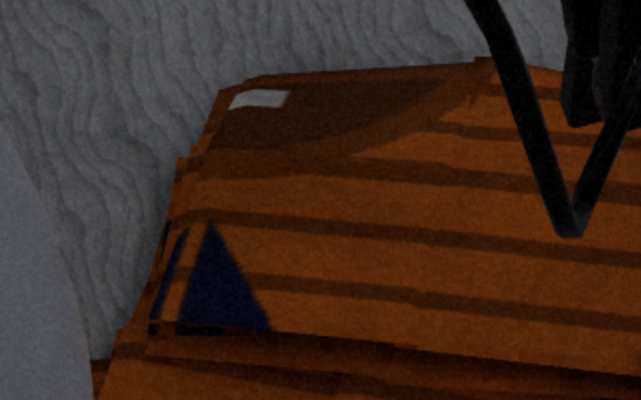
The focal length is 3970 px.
From where this photo was taken, how far away is the spot at pixel column 291, row 236?
Options: 2.461 meters | 10.454 meters | 5.072 meters | 1.194 meters
Answer:
1.194 meters
How distant is the spot at pixel column 212, row 368 from the spot at pixel column 291, row 236?
Options: 0.073 meters | 0.048 meters
Answer:
0.048 meters
Tell me the distance between the spot at pixel column 532, row 229 and the spot at pixel column 46, row 227.
Options: 0.280 meters | 0.794 meters | 0.472 meters
Answer:
0.794 meters
Estimate the camera's range to the spot at pixel column 532, row 229.
Options: 1.770 meters | 2.633 meters | 1.190 meters
Answer:
1.190 meters
please estimate depth for the spot at pixel column 212, row 368
Options: 0.237 meters | 1.177 meters | 0.690 meters | 0.404 meters
Answer:
1.177 meters
How much distance separates the camera from the spot at pixel column 329, row 340?
Options: 0.609 meters | 1.177 meters
Answer:
1.177 meters
Between the spot at pixel column 46, row 227 and the spot at pixel column 528, row 271, which is further from where the shot was taken?
Options: the spot at pixel column 528, row 271 | the spot at pixel column 46, row 227
Answer:
the spot at pixel column 528, row 271
